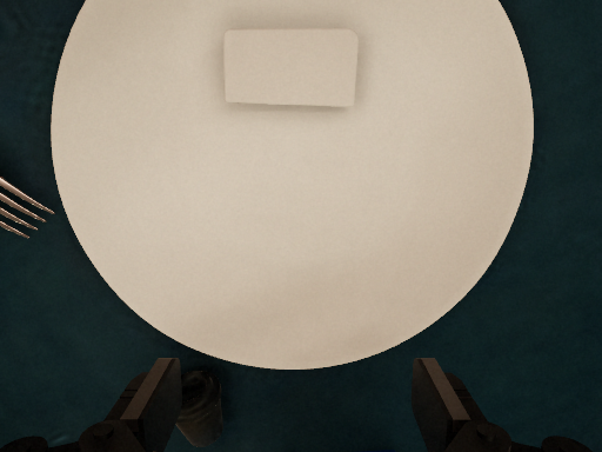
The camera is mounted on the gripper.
What's the depth of the white eraser block at <300, 64> in this frame in inches? Answer: 7.2
From this vantage point, how far off is the spot at <216, 340> in inches? Answer: 8.6
distance camera the spot at <430, 244>
Answer in inches. Answer: 8.4
